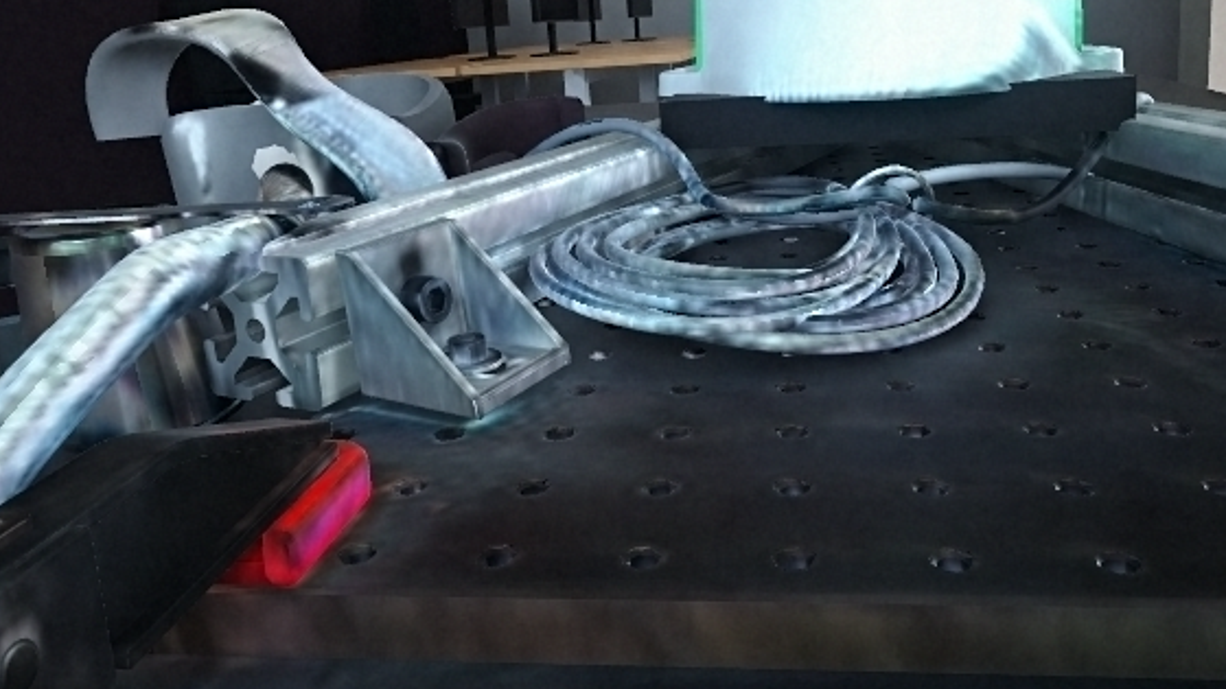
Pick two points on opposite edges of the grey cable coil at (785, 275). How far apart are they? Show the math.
True size ≈ 12.8 cm
Endpoints: (530, 264), (982, 284)
Size in the image = sqrt((982 - 530)^2 + (284 - 264)^2) = 452 px
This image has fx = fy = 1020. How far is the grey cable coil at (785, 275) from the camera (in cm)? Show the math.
Depth = focal length * true size / size in the image = 1020 * 12.8 / 452 = 28.9 cm
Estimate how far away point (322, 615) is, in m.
0.17
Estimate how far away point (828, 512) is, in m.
0.18
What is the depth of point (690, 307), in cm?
26.2
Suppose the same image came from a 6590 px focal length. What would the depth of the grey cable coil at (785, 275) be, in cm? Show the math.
Depth = focal length * true size / size in the image = 6590 * 12.8 / 452 = 186.6 cm
